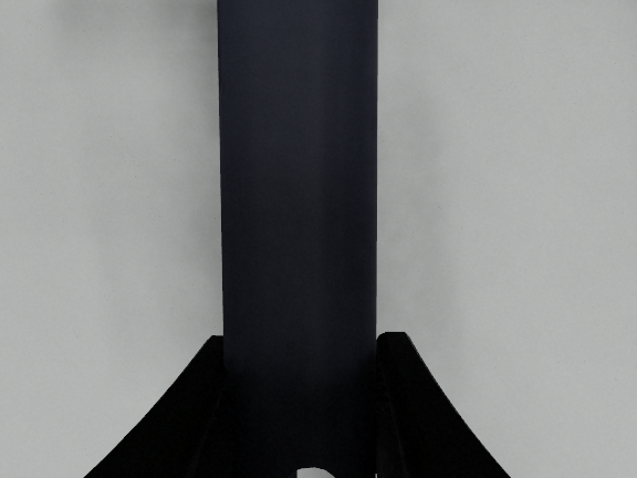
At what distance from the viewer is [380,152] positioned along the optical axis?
0.903 ft

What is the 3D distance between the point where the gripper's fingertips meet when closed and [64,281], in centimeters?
20.1

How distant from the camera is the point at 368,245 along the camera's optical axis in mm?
92

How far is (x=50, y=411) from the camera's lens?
26.6 cm

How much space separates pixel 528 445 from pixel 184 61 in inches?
10.84

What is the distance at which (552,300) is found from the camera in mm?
288

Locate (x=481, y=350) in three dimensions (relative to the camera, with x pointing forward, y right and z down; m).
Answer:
(0.286, 0.089, 0.061)

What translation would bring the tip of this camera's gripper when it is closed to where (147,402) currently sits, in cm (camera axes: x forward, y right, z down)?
(16.5, -8.5, 5.7)

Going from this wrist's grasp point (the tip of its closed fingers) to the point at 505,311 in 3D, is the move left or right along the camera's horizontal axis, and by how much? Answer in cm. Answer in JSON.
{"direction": "right", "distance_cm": 10.4}

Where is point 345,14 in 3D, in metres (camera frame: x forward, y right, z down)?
(0.085, 0.004, -0.036)

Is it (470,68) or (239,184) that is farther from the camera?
(470,68)

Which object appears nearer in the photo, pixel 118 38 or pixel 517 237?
pixel 118 38

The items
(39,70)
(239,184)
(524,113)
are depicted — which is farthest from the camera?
(524,113)

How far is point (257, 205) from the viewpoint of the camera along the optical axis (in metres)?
0.086

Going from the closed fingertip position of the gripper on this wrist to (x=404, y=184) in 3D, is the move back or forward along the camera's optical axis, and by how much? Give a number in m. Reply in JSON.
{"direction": "forward", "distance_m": 0.171}

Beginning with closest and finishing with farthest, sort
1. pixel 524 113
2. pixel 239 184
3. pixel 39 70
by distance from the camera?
1. pixel 239 184
2. pixel 39 70
3. pixel 524 113

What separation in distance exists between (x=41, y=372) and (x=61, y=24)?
0.170m

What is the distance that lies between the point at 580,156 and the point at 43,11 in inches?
11.18

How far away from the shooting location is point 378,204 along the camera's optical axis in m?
0.276

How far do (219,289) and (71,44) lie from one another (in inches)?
5.46

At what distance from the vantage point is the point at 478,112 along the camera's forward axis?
27.9 centimetres

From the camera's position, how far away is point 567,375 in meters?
0.291

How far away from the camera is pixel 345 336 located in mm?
89

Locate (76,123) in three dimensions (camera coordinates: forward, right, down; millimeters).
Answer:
(261, -118, -56)

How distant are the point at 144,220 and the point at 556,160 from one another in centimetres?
22.0

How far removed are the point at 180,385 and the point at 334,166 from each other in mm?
43
